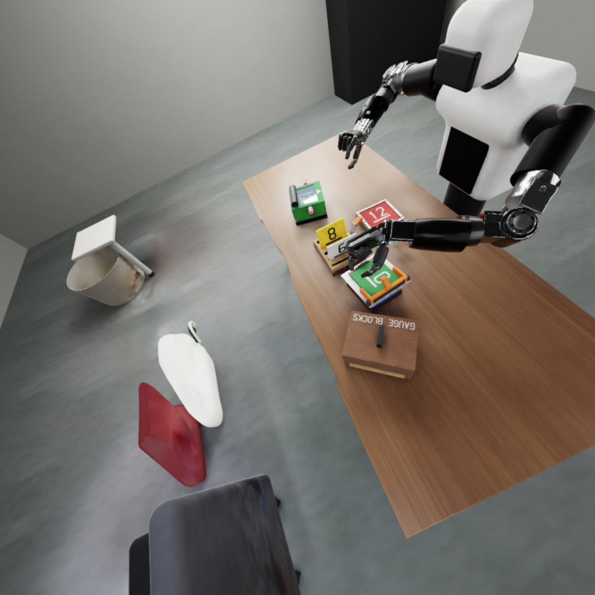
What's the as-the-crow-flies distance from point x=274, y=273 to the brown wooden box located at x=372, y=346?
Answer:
Close to 142.9 cm.
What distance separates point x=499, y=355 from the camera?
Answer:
About 67.3 cm from the camera.
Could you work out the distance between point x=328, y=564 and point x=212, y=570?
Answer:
87.1 cm
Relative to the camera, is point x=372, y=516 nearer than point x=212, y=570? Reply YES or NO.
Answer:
NO
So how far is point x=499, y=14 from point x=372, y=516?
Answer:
Just about 170.8 cm.
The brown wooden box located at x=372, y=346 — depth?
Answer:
66.7 cm from the camera.
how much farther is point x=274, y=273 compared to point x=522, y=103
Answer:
That's about 138.8 cm.
